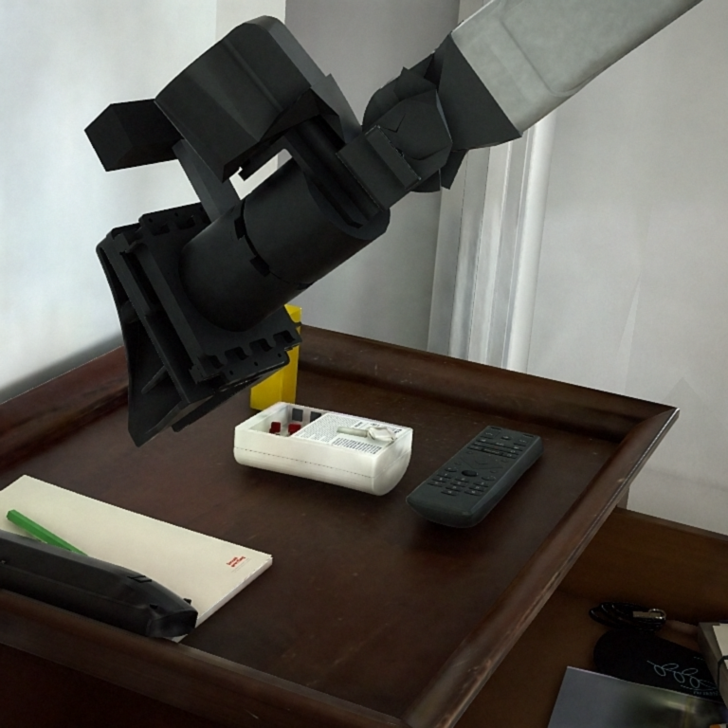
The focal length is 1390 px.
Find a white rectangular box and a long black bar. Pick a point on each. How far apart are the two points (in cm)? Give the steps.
White rectangular box: at (378, 467), depth ≈ 92.7 cm
Long black bar: at (79, 575), depth ≈ 74.6 cm
Gap across the image ≈ 16.9 cm
Depth gap = 92.7 - 74.6 = 18.1 cm
Total distance = √(gap across the image² + depth gap²) = √(16.9² + 18.1²) = 24.8 cm
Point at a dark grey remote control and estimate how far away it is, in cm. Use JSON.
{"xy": [507, 450], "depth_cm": 99.6}
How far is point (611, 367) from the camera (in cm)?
222.1
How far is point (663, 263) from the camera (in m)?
2.137
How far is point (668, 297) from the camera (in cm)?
214.8
